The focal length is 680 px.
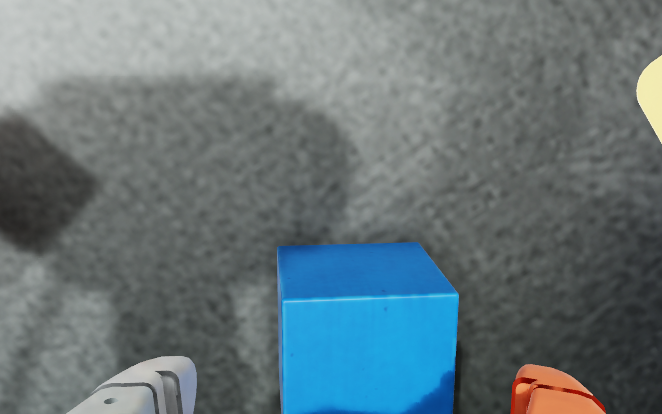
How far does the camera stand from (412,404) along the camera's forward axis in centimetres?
11.6

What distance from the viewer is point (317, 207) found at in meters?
0.14

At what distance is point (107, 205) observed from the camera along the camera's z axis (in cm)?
13.2

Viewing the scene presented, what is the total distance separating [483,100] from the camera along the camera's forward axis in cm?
13.5

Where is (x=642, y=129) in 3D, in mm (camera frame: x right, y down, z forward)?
(64, -16, 140)

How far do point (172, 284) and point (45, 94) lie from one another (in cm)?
4.3

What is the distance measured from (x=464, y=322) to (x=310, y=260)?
0.04 metres

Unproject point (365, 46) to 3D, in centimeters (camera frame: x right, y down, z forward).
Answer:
(0.7, -3.1, 13.0)

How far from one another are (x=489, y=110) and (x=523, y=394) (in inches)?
2.61

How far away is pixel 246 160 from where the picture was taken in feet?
0.44

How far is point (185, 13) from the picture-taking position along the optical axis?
0.411 ft

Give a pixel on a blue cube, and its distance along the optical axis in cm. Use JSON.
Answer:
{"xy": [350, 335], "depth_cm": 11.2}

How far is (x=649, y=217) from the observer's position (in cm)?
14.4

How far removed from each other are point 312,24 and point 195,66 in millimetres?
23

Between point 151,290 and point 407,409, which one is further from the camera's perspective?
point 151,290

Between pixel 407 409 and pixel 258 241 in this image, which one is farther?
pixel 258 241

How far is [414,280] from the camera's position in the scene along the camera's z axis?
0.386ft
